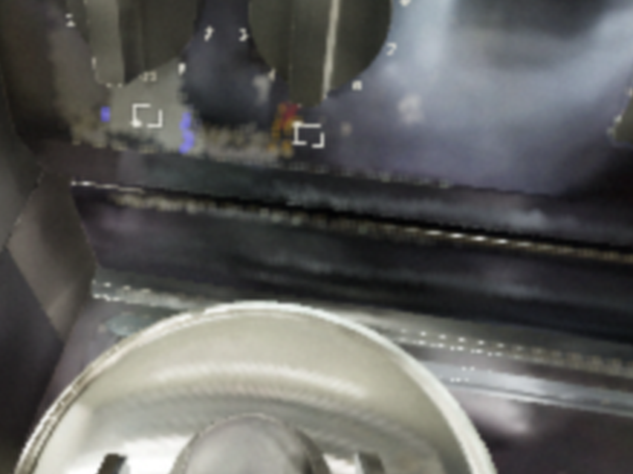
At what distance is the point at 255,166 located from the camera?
0.282m

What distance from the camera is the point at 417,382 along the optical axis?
268 millimetres

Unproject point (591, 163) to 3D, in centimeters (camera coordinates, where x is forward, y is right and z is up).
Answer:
(26.4, 11.0, 2.9)

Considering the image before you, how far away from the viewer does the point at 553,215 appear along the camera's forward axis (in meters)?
0.289

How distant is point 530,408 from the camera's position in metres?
0.376

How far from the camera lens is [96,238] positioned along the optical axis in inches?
14.76

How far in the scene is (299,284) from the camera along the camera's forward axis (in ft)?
1.262

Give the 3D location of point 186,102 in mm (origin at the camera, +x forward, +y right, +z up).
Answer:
(265, -58, 57)

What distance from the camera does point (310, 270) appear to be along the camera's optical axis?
37.1 cm

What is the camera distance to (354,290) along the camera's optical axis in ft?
1.252

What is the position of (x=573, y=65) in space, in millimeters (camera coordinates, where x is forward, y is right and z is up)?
(243, 94, 63)

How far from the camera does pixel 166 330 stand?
0.276 m
